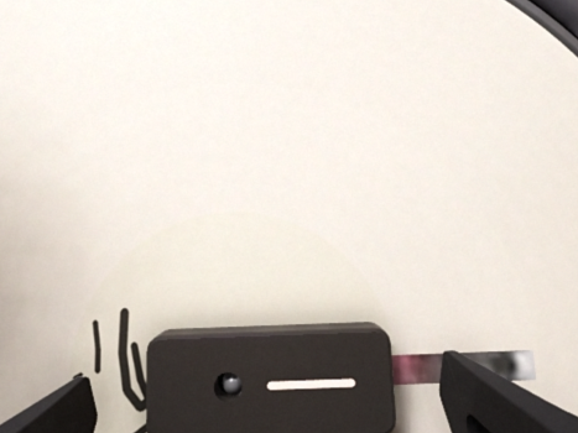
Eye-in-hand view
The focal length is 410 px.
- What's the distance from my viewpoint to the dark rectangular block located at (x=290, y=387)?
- ~4.5 in.
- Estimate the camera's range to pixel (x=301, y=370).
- ~4.5 in.
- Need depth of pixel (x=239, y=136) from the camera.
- ~5.1 in.
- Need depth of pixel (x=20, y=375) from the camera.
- ~4.9 in.
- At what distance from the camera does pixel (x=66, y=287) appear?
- ~5.0 in.
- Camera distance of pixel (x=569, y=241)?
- ~5.1 in.
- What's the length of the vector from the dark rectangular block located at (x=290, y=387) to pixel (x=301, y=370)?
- ~0.2 in.
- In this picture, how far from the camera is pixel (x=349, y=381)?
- ~4.5 in.
